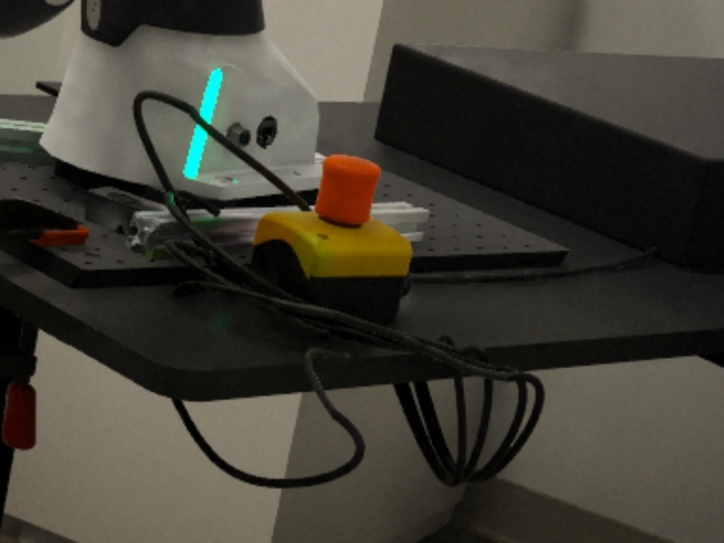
Estimate the distance between the camera and pixel 40,244. Give it in m.

1.48

When you look at this picture and think about how far things are from the camera, which would you say is nearer, pixel 89,302 or pixel 411,189?

pixel 89,302

How far into the scene is pixel 210,8, counting from the camera? Give it in m.

1.58

